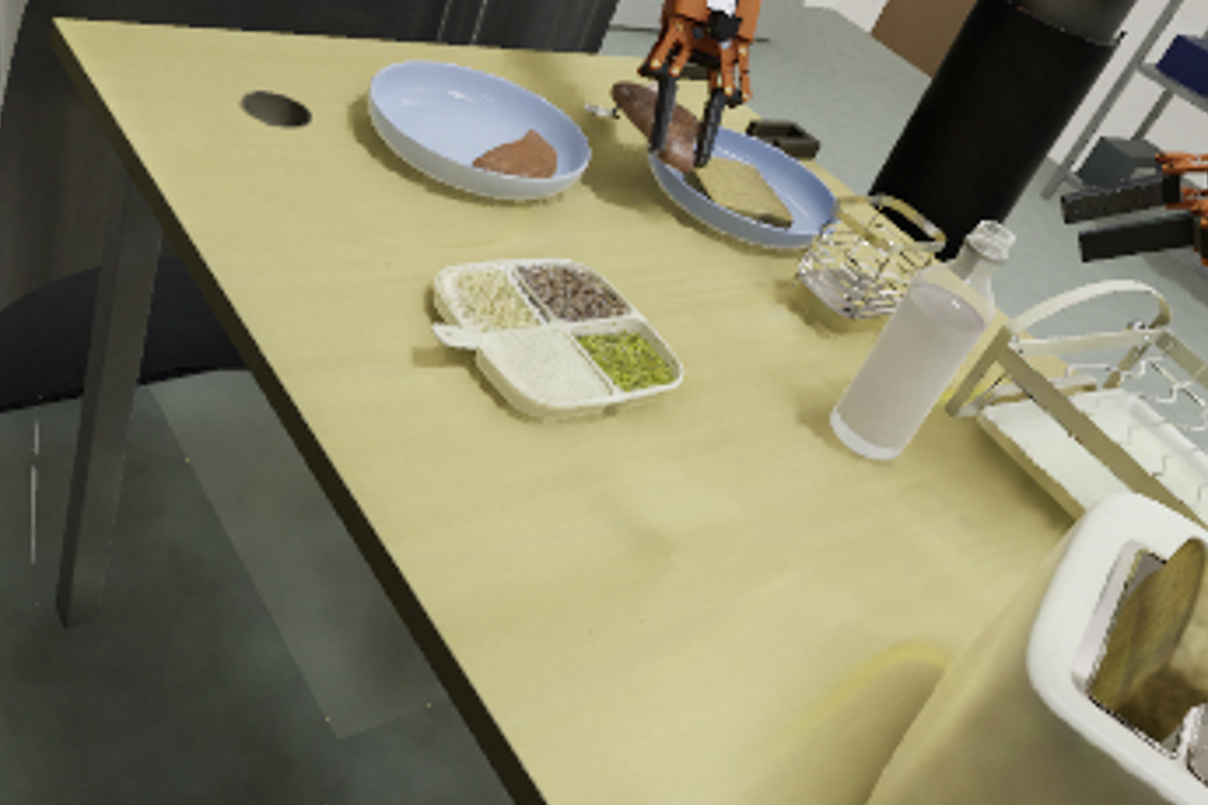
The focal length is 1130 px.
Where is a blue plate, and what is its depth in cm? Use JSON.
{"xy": [453, 127], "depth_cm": 107.5}
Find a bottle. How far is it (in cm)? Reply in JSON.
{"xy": [922, 341], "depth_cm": 81.5}
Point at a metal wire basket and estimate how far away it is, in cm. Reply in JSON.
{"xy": [873, 313], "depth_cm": 105.0}
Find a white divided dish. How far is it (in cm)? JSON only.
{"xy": [530, 407], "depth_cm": 76.5}
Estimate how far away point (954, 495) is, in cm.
87.8
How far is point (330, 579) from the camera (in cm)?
156.1
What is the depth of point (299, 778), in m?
1.31
